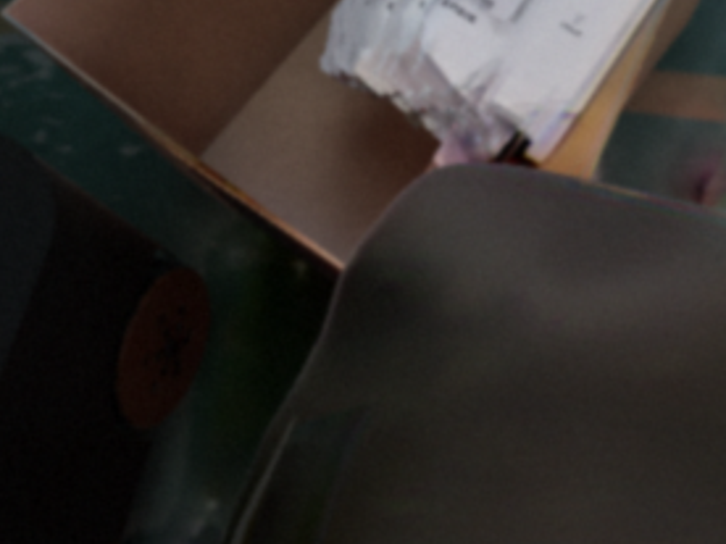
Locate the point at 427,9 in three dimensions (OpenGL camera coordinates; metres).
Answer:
(0.045, 0.175, -0.464)

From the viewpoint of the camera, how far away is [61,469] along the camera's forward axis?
500 mm

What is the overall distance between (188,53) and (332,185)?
181 millimetres

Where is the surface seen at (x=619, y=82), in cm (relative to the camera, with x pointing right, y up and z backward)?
(16.7, 12.3, -43.3)

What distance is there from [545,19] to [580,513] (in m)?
0.36

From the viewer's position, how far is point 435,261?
0.22 meters

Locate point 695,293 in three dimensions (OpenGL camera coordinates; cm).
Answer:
(10.1, -0.6, -19.6)

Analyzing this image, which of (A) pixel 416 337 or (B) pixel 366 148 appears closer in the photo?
(A) pixel 416 337

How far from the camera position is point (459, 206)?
229 mm

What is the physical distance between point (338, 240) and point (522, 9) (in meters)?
0.32

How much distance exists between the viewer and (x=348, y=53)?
517 millimetres

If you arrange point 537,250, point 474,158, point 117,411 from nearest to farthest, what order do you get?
point 537,250 < point 474,158 < point 117,411

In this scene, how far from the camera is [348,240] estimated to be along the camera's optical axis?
70.7cm

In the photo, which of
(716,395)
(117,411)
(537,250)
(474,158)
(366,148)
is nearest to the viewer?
(716,395)

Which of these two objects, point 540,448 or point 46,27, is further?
point 46,27

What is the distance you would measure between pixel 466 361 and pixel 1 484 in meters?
0.37

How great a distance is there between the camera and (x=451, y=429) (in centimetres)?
18.7

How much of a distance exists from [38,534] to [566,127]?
0.45 m

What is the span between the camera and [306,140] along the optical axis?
0.75m

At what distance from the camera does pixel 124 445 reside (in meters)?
0.58

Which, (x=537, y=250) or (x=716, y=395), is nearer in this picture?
(x=716, y=395)

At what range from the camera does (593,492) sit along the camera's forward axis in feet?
0.58

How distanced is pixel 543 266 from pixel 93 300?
0.38 meters
